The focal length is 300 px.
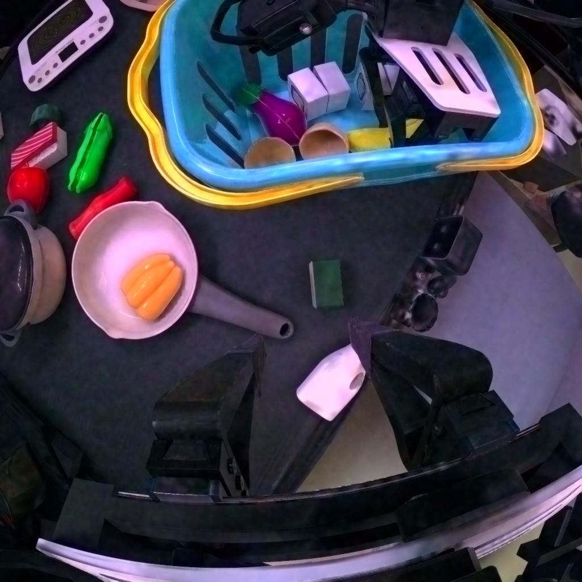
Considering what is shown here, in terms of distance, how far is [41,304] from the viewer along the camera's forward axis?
22.3 cm

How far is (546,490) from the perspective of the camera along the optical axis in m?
0.03

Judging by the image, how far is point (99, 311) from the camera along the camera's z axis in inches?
9.26

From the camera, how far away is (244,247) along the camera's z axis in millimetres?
263

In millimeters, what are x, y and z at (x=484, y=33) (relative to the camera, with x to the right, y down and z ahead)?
(148, -197, 134)

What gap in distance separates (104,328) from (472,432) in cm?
26.6

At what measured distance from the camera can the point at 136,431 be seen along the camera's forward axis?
0.27 m

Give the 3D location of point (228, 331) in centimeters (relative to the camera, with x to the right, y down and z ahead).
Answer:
(-5.6, 3.6, 26.4)

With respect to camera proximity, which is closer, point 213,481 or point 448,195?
point 213,481

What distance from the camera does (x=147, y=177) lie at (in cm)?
26.0

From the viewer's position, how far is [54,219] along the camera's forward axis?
0.853 ft

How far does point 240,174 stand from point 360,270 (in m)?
0.16

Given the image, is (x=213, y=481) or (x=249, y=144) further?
(x=249, y=144)

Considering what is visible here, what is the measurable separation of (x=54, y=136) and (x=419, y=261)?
412 millimetres

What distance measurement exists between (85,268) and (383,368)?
10.12 inches

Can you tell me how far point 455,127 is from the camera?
0.17 meters

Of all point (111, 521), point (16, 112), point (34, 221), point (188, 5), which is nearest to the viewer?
point (111, 521)

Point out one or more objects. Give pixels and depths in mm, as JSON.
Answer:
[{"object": "purple toy", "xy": [274, 123], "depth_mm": 221}, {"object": "toy cooking pot", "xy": [47, 293], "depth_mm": 226}, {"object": "green block", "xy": [321, 273], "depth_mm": 226}, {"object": "white toy stove", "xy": [75, 41], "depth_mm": 225}]
